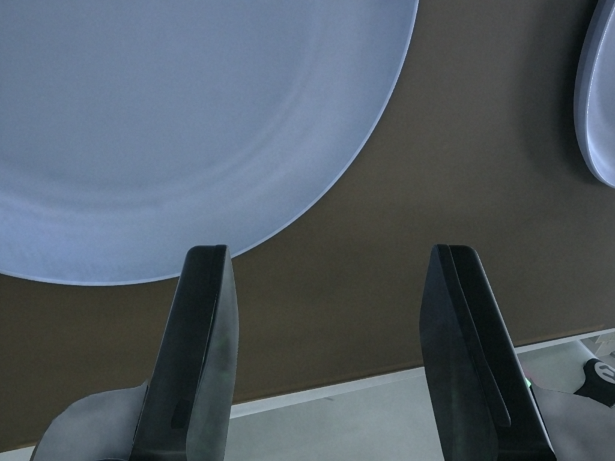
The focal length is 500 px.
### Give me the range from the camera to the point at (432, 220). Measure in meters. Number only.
0.327

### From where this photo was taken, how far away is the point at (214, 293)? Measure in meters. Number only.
0.071

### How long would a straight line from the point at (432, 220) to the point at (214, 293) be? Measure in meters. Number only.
0.273

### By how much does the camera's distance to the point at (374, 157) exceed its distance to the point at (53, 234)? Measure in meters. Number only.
0.074

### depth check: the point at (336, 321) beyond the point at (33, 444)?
yes

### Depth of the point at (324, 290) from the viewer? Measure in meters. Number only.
0.316

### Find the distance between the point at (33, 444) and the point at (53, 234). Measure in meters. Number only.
0.145

